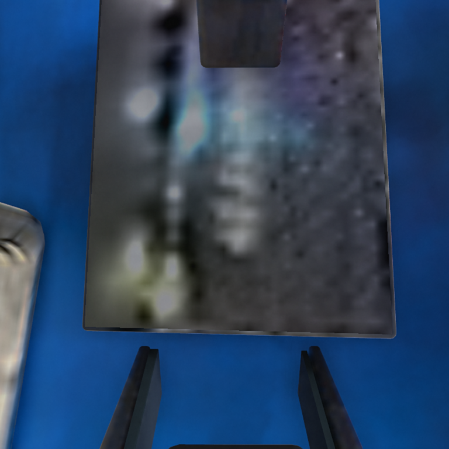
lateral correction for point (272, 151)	right
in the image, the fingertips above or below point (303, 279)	below
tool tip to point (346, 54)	5in
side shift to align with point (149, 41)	left 1in
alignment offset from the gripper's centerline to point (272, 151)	right 1in, then up 3in
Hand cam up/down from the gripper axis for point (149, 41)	up
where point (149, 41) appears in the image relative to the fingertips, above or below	above
